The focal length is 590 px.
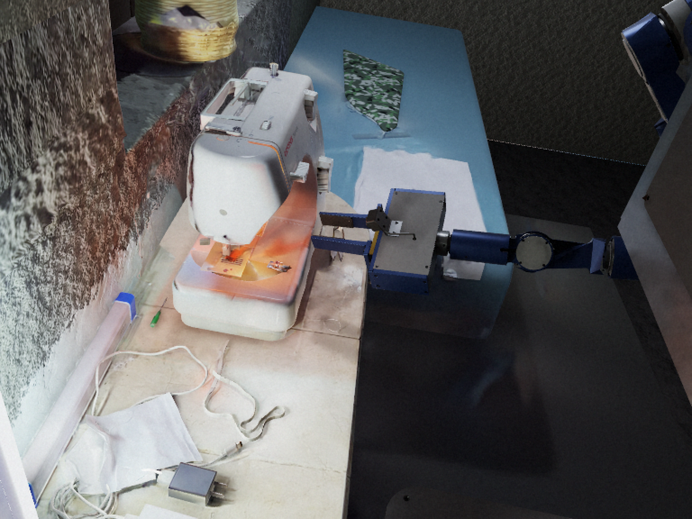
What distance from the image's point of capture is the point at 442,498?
1.15 m

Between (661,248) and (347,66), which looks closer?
(661,248)

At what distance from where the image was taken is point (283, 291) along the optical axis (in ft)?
2.76

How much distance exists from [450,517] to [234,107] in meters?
0.83

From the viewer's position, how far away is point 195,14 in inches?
41.39

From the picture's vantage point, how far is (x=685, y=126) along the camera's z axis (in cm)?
52.4

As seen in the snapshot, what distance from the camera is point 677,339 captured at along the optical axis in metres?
0.48

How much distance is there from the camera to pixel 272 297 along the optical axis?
2.718ft

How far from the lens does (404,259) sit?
820 mm

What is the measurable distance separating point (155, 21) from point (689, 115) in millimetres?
889

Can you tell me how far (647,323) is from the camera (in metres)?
2.24

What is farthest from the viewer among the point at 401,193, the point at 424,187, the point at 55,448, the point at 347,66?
the point at 347,66

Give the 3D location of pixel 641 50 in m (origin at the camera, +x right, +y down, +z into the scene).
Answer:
(0.356, -0.251, 0.713)

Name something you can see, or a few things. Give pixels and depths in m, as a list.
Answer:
- white cloth (162, 424): 0.737 m
- camouflage fabric (364, 81): 2.107 m
- unlit tube lamp (55, 444): 0.668 m
- white sewing machine (231, 167): 0.722 m
- white elastic strip (254, 429): 0.749 m
- black charger plug (201, 490): 0.657 m

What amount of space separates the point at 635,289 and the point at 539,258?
184.6 cm

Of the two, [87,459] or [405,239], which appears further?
[405,239]

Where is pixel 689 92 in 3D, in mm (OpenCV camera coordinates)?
(311, -151, 536)

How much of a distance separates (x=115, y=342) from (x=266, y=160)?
330mm
